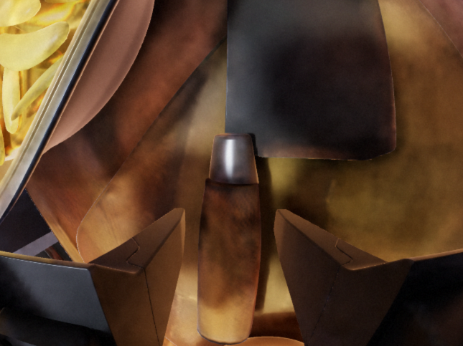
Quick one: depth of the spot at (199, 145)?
Estimated at 12.1 centimetres.
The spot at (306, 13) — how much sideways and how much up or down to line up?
Translate 3.0 centimetres to the right and 8.8 centimetres up.
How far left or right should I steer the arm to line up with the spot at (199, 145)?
1.4 centimetres to the left.
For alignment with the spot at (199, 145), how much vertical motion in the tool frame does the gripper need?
I'd say 2.7 centimetres up.
